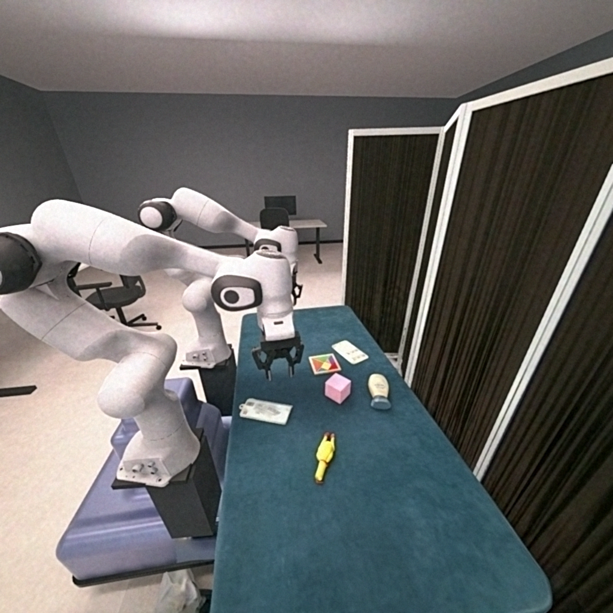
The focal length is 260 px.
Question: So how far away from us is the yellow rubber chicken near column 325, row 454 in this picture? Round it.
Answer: 76 cm

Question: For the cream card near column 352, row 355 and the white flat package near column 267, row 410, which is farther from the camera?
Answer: The cream card

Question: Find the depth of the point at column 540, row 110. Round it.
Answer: 78 cm

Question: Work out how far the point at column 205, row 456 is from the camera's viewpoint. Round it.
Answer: 85 cm

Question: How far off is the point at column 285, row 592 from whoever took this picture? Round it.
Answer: 53 cm

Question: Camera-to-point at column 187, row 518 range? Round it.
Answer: 83 cm

